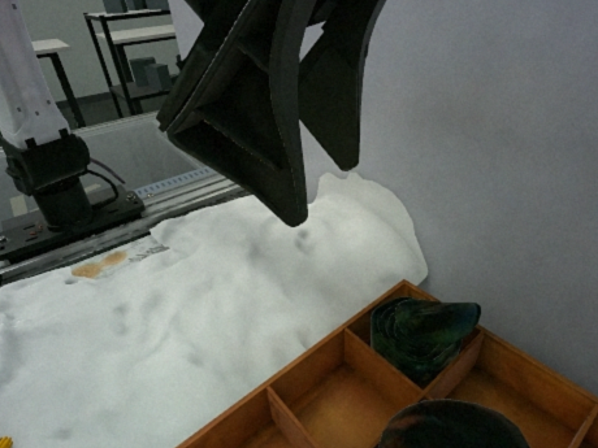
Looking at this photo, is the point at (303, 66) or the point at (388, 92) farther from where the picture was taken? the point at (388, 92)
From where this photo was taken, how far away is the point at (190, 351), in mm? around 351 millimetres
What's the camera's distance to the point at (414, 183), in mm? around 393 millimetres
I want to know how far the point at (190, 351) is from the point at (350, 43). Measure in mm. around 291 millimetres
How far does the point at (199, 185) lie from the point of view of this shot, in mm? around 687 millimetres
